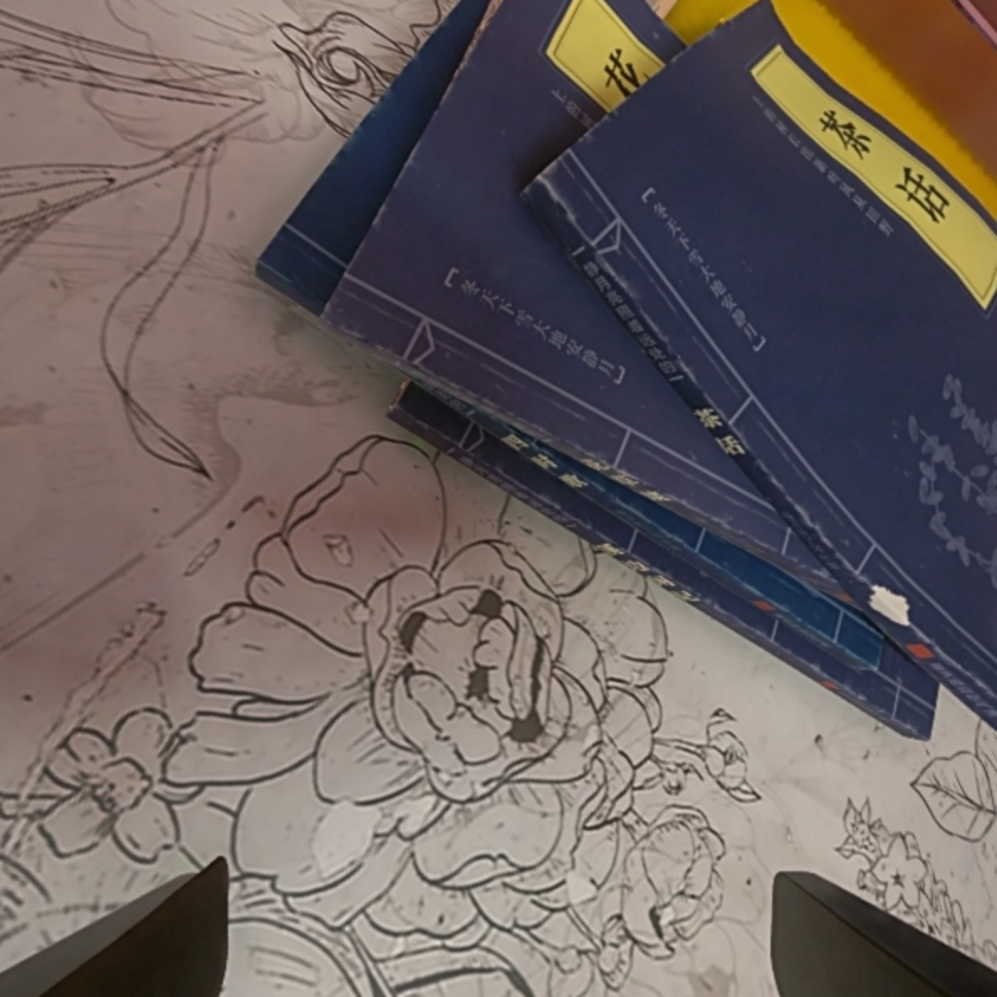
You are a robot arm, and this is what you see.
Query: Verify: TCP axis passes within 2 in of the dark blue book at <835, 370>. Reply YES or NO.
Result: NO
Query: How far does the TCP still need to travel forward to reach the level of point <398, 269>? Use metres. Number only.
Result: 0.053
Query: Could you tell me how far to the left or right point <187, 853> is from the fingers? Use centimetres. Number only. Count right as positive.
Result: -5.5
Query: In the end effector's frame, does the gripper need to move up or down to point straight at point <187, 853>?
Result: down
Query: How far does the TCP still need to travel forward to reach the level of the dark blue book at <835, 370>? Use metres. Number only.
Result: 0.079
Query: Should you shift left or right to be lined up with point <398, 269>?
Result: left
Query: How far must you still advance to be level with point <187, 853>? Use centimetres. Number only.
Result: 3.5
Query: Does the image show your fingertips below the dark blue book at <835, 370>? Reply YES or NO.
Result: YES
